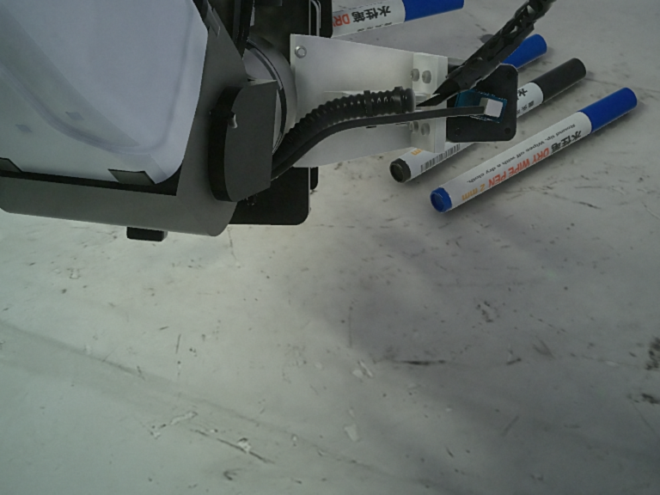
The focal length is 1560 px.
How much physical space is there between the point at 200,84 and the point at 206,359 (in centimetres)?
29.2

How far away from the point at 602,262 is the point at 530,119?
12.1cm

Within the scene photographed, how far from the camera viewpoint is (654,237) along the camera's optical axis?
2.501 ft

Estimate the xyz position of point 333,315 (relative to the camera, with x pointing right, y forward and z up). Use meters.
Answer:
(0.001, 0.731, -0.032)

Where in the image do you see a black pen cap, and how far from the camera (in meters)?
(554,78), 0.847 meters

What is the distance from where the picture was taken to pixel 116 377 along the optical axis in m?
0.707

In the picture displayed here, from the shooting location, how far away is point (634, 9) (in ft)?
3.017

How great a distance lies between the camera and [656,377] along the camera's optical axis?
0.690m

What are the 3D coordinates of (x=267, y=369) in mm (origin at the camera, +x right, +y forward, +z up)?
(-28, 706, -56)

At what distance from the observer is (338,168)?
0.818 meters

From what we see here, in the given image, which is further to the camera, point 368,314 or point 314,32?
point 368,314

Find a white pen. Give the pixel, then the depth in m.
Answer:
(394, 12), 0.818 m

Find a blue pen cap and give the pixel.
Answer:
(616, 105)

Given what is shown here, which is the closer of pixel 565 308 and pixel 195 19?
pixel 195 19

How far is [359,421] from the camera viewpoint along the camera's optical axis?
679 millimetres

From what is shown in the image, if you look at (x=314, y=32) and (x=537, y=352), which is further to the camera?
(x=537, y=352)

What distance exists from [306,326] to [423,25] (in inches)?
10.37

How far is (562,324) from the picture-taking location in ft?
2.358

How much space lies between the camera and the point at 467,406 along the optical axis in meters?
0.683
